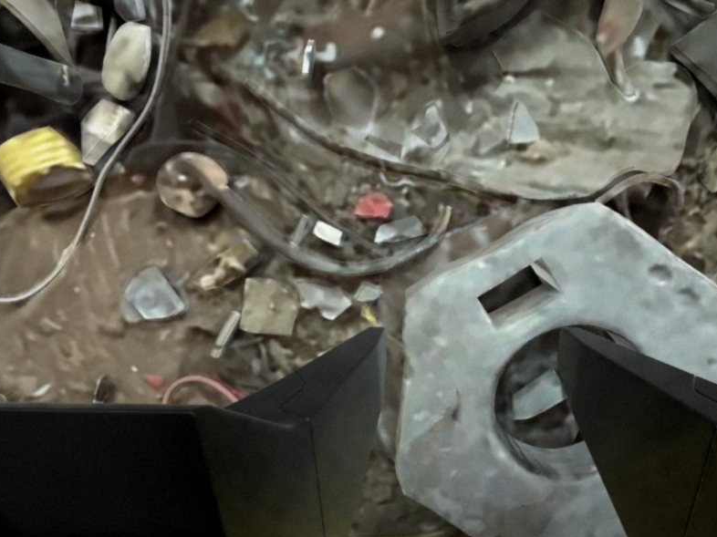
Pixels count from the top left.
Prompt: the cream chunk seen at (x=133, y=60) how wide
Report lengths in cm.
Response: 2.1

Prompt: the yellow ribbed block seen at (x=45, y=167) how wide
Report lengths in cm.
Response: 3.8

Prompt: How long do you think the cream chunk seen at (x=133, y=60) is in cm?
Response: 3.7

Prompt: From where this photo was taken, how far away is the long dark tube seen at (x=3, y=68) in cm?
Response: 18.3

